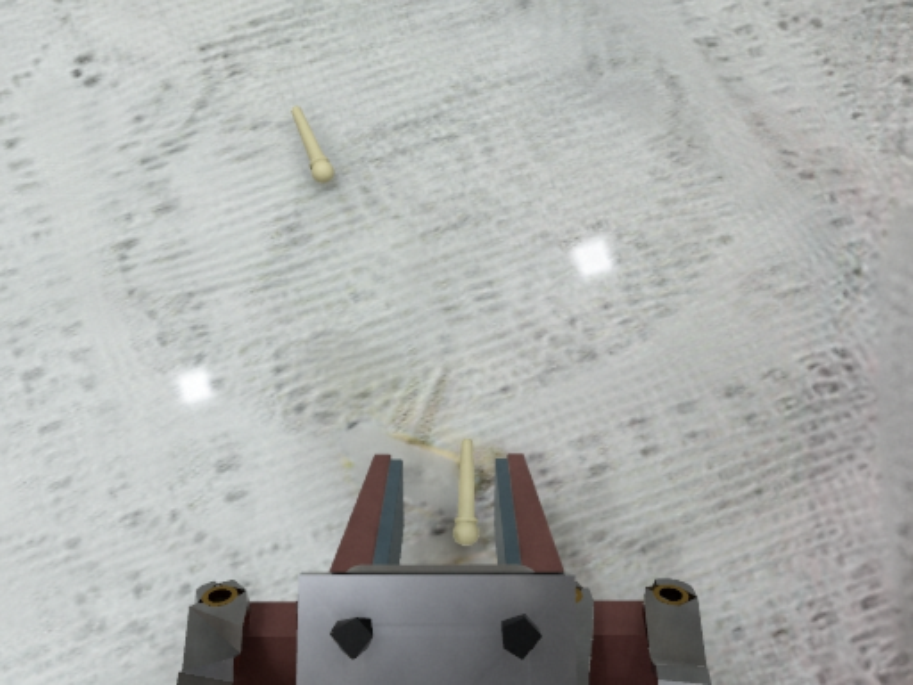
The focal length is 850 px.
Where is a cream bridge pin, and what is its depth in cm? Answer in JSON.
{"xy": [464, 527], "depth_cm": 23.3}
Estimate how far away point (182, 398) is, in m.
0.251
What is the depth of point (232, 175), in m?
0.273
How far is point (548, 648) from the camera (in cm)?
8.2
